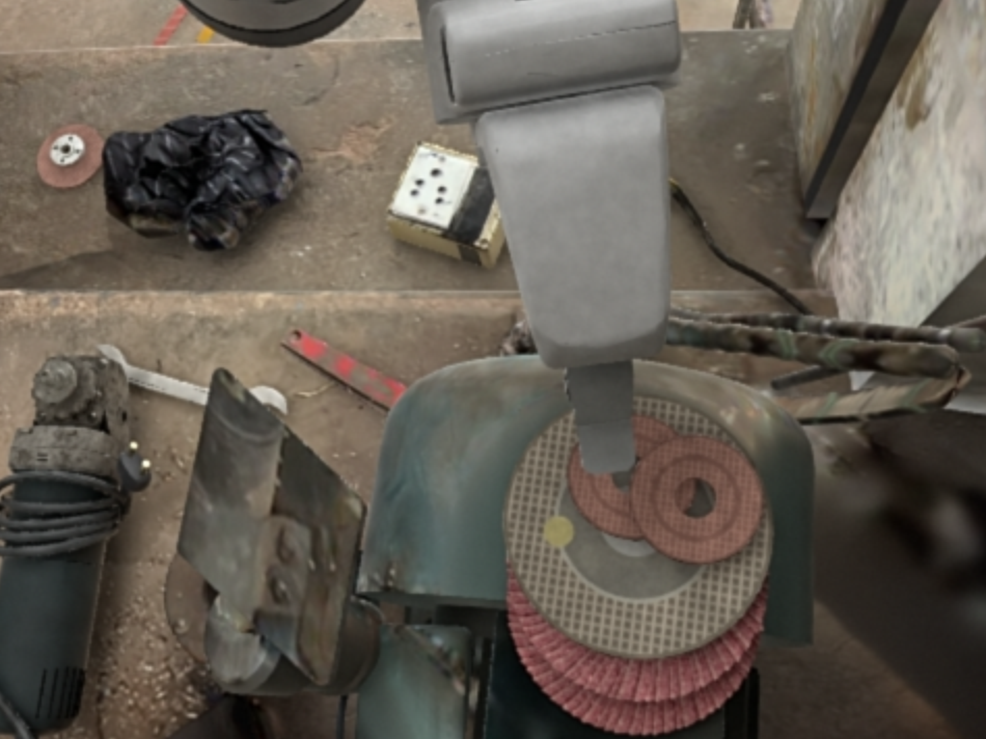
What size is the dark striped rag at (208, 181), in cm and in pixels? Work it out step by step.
True size ≈ 16.1 cm
Edge pixels: (103, 194), (302, 171)
Size in the image = √((302 − 103)² + (194 − 171)²) = 200 px
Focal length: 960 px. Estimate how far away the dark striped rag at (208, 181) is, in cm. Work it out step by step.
Depth = focal length × true size ÷ size in the image = 960 × 16.1 ÷ 200 = 77.3 cm
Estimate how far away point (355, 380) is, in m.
0.70
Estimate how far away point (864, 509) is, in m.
0.62
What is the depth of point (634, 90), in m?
0.27
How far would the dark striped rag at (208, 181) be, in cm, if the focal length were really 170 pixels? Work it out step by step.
Depth = focal length × true size ÷ size in the image = 170 × 16.1 ÷ 200 = 13.7 cm
